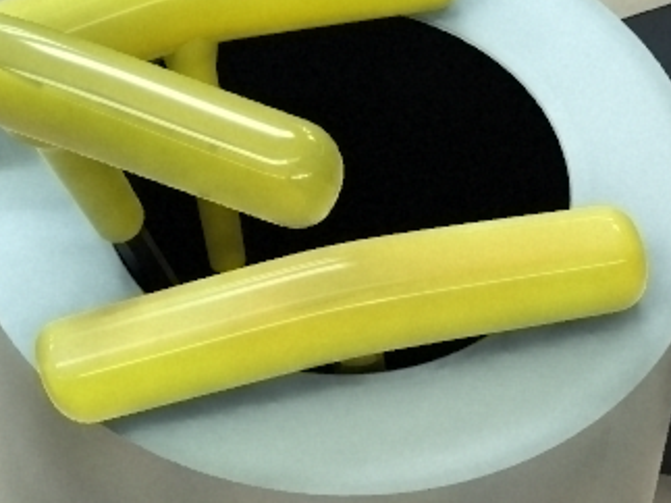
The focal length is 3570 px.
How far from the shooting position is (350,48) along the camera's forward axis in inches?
19.94

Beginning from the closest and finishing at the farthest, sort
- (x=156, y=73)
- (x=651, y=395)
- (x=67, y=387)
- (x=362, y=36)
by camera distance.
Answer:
(x=156, y=73), (x=67, y=387), (x=651, y=395), (x=362, y=36)

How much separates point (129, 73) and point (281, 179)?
0.073 feet

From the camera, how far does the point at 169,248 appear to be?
20.80 inches

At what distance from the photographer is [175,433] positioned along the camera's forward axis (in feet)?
1.49

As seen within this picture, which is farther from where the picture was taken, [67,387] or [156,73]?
[67,387]

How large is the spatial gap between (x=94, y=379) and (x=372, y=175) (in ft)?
0.32

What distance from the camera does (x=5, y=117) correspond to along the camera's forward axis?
0.42 meters

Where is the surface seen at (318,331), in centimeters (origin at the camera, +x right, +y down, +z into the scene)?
(-0.2, 1.0, 44.6)

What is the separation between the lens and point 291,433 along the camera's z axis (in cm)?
45.4

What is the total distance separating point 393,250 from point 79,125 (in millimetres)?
52

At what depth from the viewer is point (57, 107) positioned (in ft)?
1.36

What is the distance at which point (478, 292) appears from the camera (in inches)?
17.73

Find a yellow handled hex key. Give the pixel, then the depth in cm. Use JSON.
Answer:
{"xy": [607, 267], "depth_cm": 45.6}

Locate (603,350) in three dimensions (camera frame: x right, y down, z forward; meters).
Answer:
(0.035, 0.013, 0.465)

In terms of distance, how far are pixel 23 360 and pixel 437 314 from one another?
5.4cm

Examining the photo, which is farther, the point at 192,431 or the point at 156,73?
the point at 192,431

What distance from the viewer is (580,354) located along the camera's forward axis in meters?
0.46
